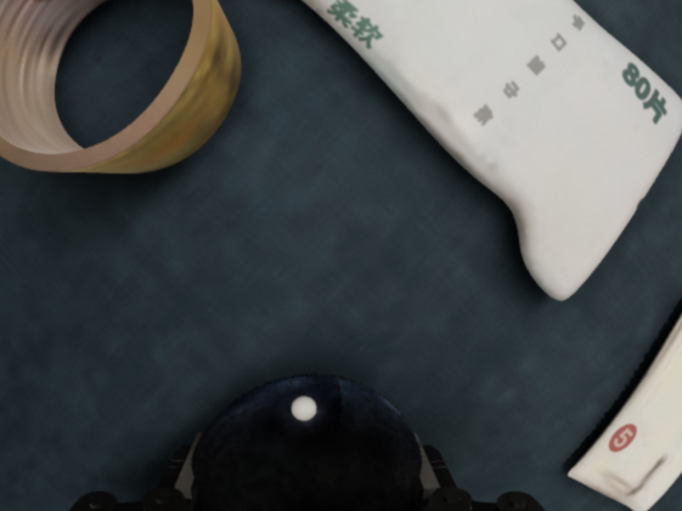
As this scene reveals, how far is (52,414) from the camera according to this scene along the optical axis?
0.182 m

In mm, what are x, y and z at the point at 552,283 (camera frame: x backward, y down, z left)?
(-170, 11, -85)

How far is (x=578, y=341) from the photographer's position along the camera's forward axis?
0.198 m

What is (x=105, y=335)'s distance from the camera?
17.9cm

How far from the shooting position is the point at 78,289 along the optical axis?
175 millimetres

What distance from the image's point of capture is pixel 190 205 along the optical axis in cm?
17.5

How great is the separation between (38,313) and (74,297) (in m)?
0.023

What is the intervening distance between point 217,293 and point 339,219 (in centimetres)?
5.8

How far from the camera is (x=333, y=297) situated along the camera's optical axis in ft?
0.607

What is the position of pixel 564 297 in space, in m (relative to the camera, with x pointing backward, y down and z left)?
(-0.174, 0.018, -0.093)

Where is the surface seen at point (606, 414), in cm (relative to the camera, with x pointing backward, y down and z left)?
(-20.6, 8.5, -14.3)

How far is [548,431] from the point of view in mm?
204

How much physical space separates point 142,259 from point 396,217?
0.106 metres

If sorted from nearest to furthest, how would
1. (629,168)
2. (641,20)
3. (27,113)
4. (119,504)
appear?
(119,504) → (27,113) → (629,168) → (641,20)

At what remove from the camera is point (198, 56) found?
0.113m

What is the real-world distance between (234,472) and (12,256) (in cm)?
14.7

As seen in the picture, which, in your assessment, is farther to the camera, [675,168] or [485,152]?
[675,168]

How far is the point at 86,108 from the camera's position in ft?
0.542

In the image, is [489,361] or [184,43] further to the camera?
[489,361]

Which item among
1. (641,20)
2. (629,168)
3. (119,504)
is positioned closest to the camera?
(119,504)

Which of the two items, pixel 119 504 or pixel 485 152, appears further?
pixel 485 152

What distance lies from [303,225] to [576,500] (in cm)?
21.9

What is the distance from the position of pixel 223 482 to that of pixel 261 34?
163mm
